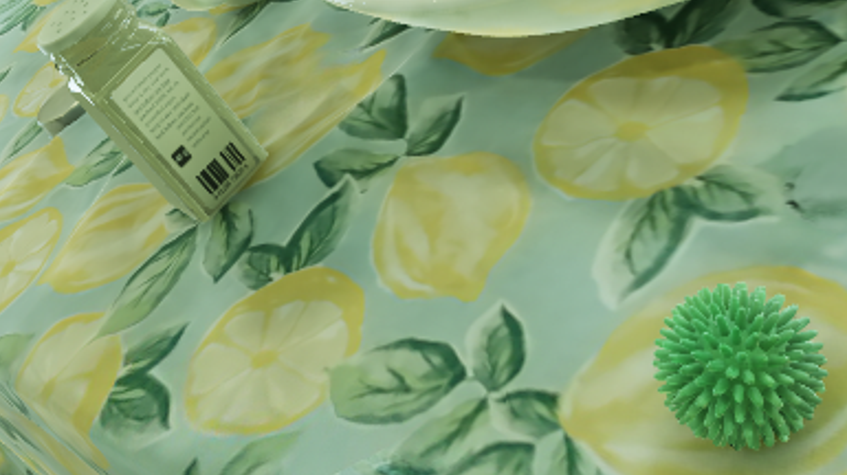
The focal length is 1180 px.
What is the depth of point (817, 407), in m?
0.28
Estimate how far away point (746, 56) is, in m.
0.40
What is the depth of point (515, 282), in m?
0.38
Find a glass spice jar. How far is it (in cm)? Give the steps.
Position in the image: (157, 75)
Opposite edges: (65, 4), (236, 193)
Span in the image = sqrt((236 - 65)^2 + (193 - 4)^2) = 255 px
Actual span: about 10.6 cm
Depth = focal length * actual span / span in the image = 1180 * 10.6 / 255 = 49.1 cm
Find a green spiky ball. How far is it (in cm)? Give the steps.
Position in the image: (713, 385)
Opposite edges: (682, 424), (798, 308)
Span in the image = sqrt((798 - 682)^2 + (424 - 308)^2) = 164 px
Actual span: about 3.8 cm
Depth = focal length * actual span / span in the image = 1180 * 3.8 / 164 = 27.3 cm
